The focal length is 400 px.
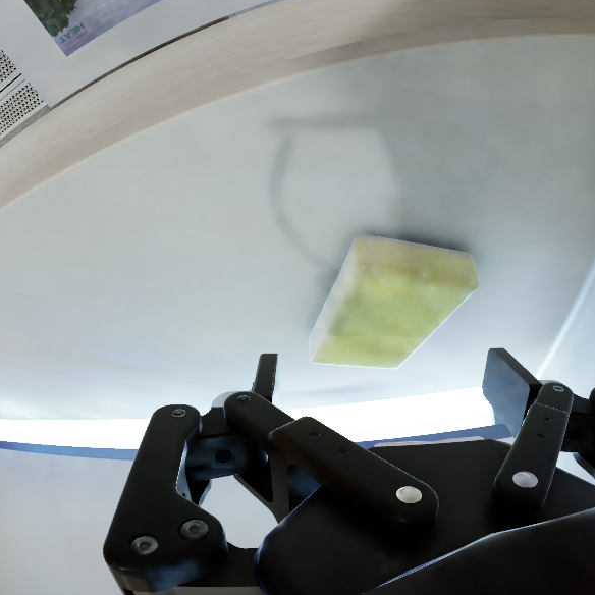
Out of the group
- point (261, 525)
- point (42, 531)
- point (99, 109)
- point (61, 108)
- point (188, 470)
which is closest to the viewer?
point (188, 470)

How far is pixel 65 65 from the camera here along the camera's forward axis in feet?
0.848

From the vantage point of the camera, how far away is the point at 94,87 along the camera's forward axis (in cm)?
27.1

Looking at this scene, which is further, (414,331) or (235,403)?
(414,331)

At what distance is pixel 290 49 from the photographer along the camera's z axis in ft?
0.564

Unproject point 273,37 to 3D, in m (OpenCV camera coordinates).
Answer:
(-0.014, -0.142, 0.189)

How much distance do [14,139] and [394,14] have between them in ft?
1.142

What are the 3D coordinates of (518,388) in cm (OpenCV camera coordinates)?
(7.8, 3.1, 12.5)

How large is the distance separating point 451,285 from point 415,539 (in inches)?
5.81

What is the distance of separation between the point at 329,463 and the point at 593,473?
0.313 ft

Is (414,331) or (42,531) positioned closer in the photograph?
(414,331)

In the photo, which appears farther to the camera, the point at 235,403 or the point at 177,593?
the point at 235,403

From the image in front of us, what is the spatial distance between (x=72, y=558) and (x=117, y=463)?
182 mm

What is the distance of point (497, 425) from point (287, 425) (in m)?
0.378

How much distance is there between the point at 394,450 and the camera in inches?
3.57

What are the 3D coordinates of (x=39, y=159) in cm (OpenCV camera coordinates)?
(-17.5, -9.6, 22.6)

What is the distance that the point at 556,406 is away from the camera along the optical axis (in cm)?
9.9

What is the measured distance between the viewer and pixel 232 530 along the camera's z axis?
42.1 cm

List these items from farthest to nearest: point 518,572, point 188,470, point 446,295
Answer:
1. point 446,295
2. point 188,470
3. point 518,572

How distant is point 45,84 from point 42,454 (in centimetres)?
60.2

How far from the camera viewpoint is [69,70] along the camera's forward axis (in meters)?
0.263

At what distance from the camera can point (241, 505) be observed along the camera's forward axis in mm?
435

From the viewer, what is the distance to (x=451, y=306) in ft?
0.677
